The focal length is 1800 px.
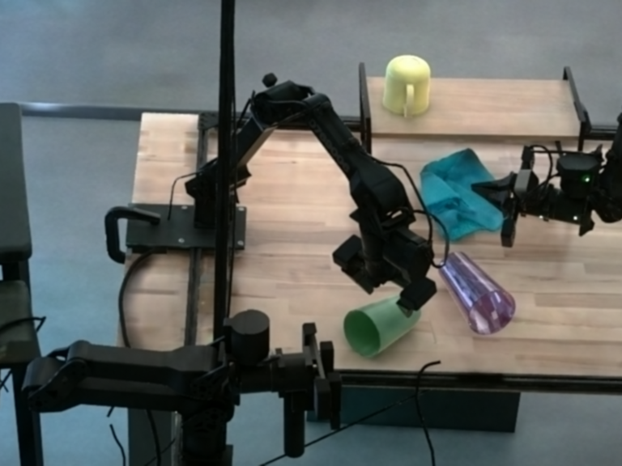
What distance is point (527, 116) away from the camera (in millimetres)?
3375

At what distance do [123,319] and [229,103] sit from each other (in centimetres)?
56.0

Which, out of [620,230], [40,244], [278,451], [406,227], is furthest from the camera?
[40,244]

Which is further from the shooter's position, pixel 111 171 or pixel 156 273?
pixel 111 171

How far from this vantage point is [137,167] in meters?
3.441

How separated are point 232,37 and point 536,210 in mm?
775

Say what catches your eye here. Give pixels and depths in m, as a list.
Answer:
- purple cup (469, 289): 3.063 m
- green cup (374, 332): 3.062 m
- wooden shelf (490, 109): 3.388 m
- yellow mug (410, 73): 3.312 m

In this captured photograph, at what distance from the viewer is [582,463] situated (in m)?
4.004

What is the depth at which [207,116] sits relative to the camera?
355.1 centimetres

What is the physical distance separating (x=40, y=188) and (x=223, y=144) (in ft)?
6.998

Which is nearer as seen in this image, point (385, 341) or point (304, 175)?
point (385, 341)

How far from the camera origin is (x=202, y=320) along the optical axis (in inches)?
121.17

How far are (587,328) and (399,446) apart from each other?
3.299ft

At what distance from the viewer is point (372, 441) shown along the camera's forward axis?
4030 millimetres

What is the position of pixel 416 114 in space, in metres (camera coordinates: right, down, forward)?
(0.198, -0.222, 3.358)

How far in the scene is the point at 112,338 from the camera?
4.277 meters

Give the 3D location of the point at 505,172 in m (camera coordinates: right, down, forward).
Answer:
(0.378, -0.117, 3.481)

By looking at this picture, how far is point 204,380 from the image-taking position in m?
2.624
